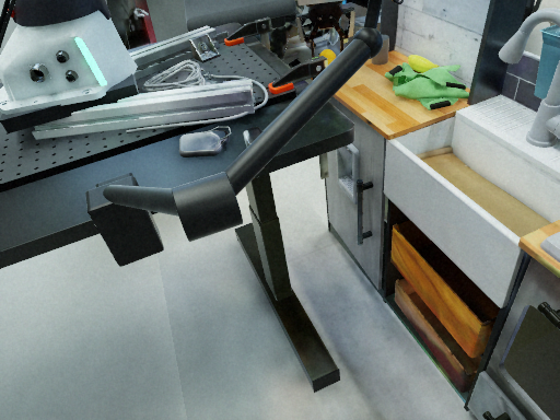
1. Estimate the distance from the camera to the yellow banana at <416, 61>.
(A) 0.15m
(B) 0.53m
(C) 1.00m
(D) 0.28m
C
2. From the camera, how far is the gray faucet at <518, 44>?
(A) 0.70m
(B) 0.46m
A
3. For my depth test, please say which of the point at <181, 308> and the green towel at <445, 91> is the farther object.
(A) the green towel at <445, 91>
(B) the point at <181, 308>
B
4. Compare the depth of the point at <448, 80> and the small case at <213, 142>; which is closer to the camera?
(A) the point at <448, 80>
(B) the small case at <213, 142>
B
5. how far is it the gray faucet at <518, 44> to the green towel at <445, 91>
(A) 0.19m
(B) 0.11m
A
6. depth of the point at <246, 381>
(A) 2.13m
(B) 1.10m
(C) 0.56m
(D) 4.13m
B
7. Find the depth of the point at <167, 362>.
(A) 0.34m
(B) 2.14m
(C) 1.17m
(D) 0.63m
C
